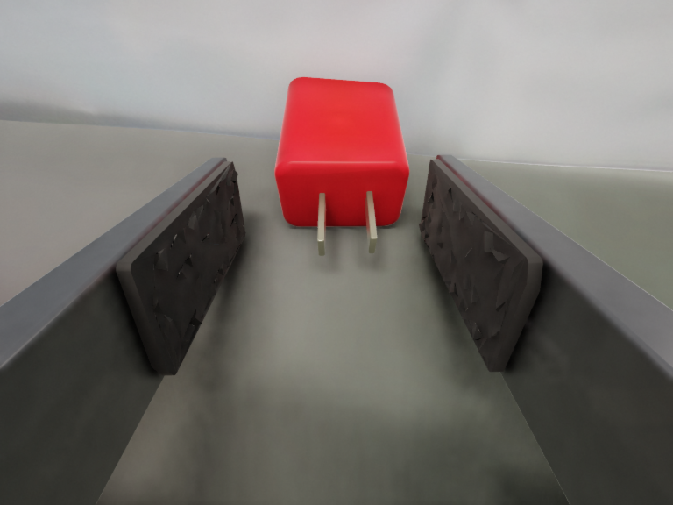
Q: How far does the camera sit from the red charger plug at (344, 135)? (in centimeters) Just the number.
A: 8.9
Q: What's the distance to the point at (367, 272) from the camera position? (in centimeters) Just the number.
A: 9.3
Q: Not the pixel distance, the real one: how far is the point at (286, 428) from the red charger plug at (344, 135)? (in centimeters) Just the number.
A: 7.3
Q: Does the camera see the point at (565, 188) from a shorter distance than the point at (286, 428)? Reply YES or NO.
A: NO.
